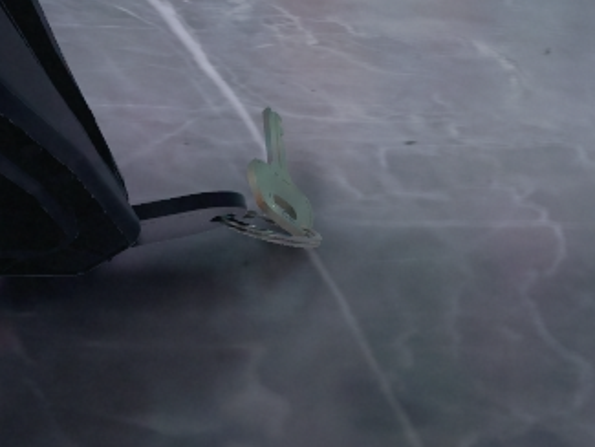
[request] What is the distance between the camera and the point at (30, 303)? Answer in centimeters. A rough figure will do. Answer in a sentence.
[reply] Its depth is about 25 centimetres.
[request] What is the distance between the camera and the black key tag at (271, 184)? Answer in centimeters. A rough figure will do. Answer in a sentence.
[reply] Its depth is about 26 centimetres.
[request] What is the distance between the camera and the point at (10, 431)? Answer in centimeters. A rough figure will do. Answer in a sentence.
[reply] Its depth is about 21 centimetres.
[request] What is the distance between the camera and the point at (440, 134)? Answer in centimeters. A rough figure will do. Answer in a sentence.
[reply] Its depth is about 30 centimetres.
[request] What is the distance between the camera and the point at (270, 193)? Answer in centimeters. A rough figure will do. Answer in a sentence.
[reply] Its depth is about 26 centimetres.
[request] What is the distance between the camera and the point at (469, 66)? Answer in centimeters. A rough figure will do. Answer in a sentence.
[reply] Its depth is about 34 centimetres.
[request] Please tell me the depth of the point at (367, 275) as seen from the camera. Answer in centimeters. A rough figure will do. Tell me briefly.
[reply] Approximately 25 centimetres.
